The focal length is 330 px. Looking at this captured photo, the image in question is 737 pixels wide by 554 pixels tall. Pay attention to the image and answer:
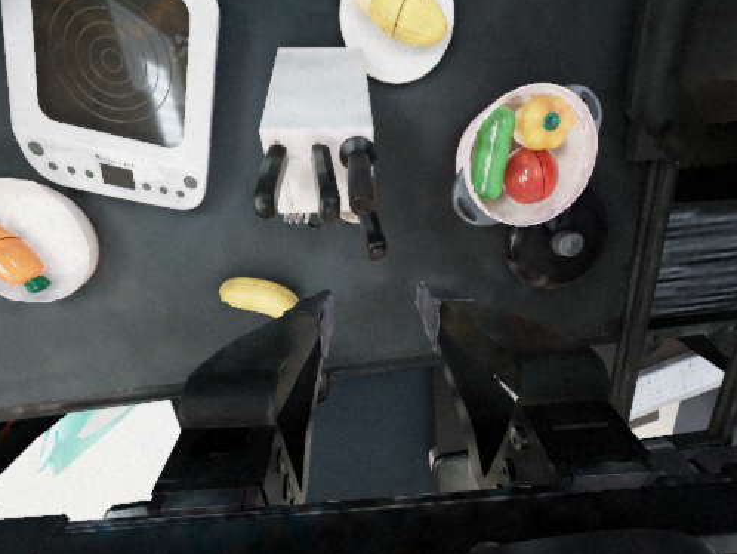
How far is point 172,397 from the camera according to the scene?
0.407 m

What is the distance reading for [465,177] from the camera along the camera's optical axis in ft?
0.966

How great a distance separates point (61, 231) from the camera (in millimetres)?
333

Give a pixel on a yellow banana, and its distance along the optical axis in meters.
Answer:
(276, 294), 0.341 meters

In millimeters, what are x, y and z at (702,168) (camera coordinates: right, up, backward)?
(366, 119, -359)

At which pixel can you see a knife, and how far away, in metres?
(369, 224), 0.211 metres

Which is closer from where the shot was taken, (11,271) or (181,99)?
(181,99)

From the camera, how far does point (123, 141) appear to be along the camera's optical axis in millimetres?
284

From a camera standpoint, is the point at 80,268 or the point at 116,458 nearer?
the point at 80,268

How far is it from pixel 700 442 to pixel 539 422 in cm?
62.7

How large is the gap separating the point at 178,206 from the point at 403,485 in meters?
0.779

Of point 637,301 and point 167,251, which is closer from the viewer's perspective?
point 167,251

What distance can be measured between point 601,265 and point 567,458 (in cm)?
40.7

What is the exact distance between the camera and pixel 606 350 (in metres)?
0.735

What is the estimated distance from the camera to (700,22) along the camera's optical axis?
0.274m

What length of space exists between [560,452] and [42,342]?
1.664 ft

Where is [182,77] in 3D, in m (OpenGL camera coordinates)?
(-0.151, 0.162, -0.271)

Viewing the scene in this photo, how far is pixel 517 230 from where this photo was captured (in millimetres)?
354

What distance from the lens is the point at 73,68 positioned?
26.5cm
